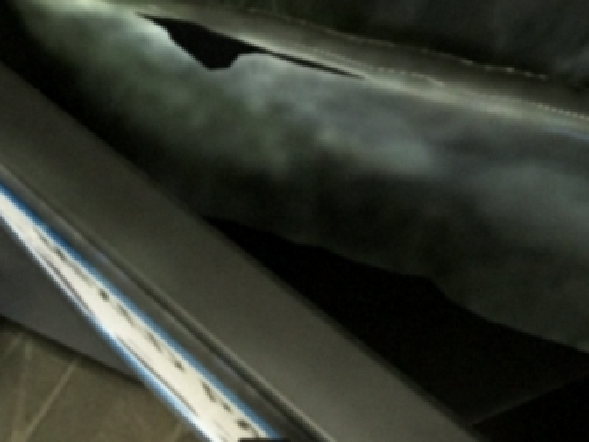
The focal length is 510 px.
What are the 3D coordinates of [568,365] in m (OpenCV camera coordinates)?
(0.164, 0.088, 0.300)

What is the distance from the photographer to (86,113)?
0.254 meters

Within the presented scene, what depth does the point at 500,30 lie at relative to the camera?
510 millimetres

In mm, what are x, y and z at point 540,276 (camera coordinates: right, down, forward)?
(101, 24, 208)

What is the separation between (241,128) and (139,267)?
12.3 centimetres

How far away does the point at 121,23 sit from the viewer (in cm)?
19.9

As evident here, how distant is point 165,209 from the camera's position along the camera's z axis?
0.112 metres

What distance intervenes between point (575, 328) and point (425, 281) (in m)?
0.083

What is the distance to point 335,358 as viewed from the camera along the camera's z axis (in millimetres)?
94

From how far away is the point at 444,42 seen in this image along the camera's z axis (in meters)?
0.541

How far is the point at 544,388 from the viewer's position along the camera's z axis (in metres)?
0.348

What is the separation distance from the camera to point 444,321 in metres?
0.322

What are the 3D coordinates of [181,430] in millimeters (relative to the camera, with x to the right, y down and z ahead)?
(-166, 312, 727)

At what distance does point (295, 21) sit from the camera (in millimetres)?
185
